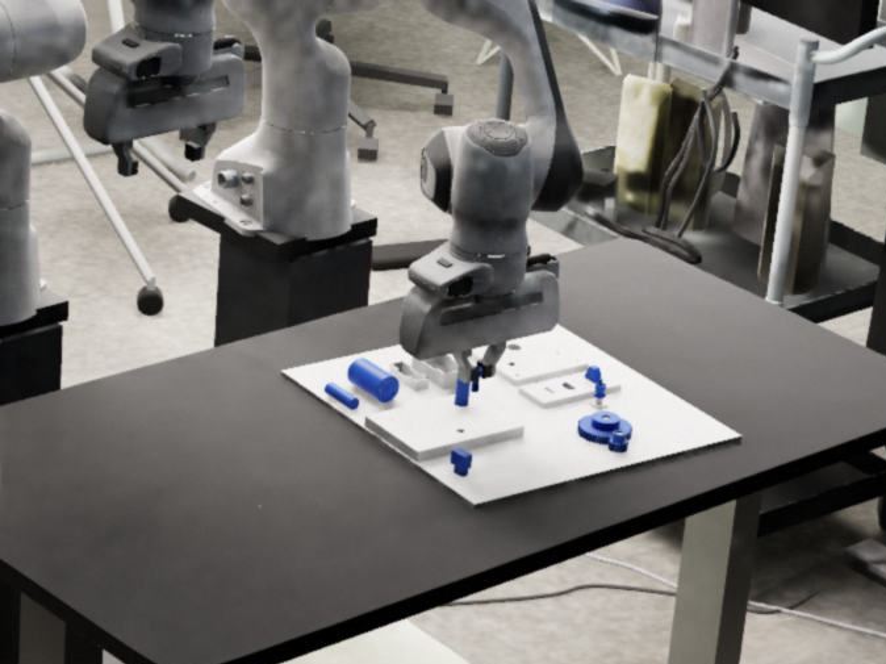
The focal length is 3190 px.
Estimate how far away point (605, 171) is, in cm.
541.4
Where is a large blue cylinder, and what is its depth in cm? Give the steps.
Pixel: (355, 375)
Edges: (350, 365), (395, 394)
Size in pixels = √((395 - 350)² + (394 - 365)²) = 54 px
Physical size ≈ 6.5 cm
Depth = focal length × physical size / size in pixels = 3190 × 6.5 / 54 = 384.0 cm
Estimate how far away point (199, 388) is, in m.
3.671
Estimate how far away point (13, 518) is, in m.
3.339
